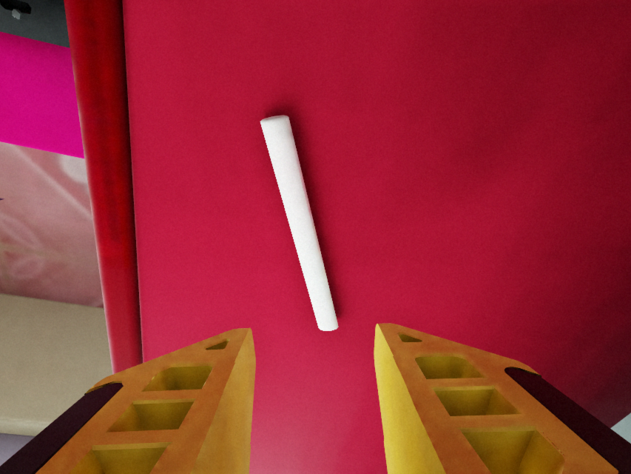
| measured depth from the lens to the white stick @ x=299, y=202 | 10.2 centimetres. |
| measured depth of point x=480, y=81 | 8.8 centimetres. |
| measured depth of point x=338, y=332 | 13.9 centimetres. |
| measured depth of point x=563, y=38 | 8.3 centimetres. |
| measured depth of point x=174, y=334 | 13.7 centimetres. |
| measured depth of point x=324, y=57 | 8.5 centimetres. |
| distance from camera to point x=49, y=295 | 101.2 centimetres. |
